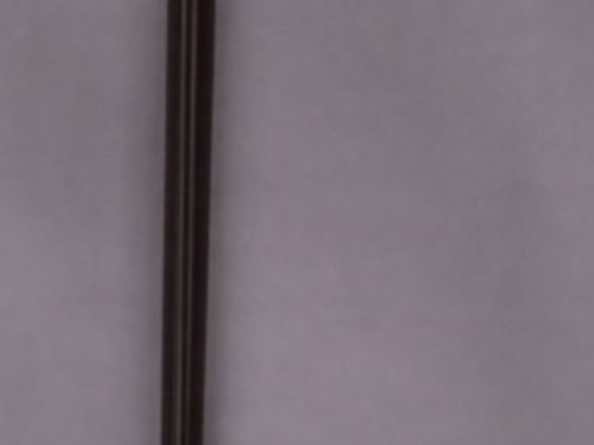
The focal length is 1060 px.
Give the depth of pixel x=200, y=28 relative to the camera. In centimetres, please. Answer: 12.2cm
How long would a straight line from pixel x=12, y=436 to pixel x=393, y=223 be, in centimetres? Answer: 5.8cm
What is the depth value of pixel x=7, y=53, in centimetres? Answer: 12.6cm
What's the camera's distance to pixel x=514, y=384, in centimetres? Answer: 14.3cm
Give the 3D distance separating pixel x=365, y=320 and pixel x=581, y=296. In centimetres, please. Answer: 2.8cm
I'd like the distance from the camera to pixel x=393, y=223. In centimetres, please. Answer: 13.6cm
